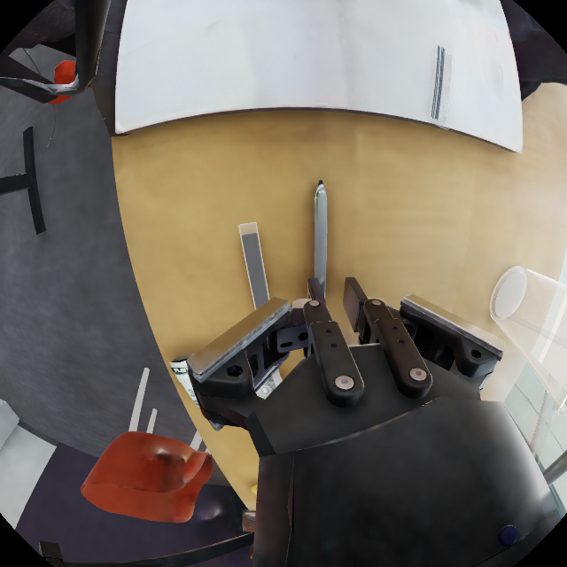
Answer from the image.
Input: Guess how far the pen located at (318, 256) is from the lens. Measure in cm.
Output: Looks like 16.2 centimetres.
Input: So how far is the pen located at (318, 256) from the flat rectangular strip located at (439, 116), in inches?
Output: It comes to 4.9 inches.
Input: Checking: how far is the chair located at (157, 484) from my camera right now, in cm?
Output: Estimated at 60.4 centimetres.
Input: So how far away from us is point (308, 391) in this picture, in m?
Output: It's 0.075 metres away.
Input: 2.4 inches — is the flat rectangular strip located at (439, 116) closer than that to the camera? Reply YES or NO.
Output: NO
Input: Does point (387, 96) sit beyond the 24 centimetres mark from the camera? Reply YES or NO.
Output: NO
